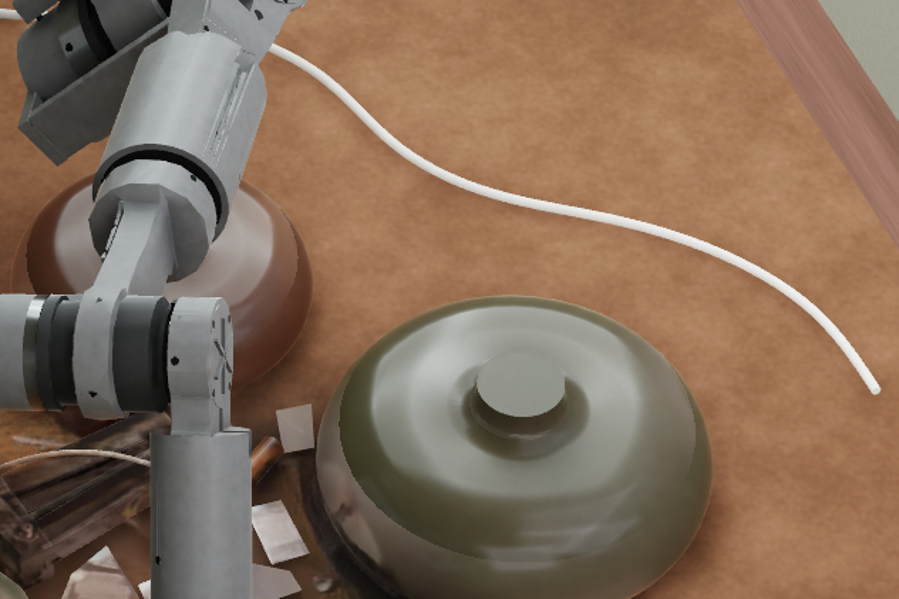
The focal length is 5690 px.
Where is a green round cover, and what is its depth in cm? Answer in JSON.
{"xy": [519, 491], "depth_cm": 251.5}
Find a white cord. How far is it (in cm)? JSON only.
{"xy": [592, 214], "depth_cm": 269.6}
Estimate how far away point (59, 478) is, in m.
2.541
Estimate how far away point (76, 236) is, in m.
2.616
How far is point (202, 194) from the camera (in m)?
2.314
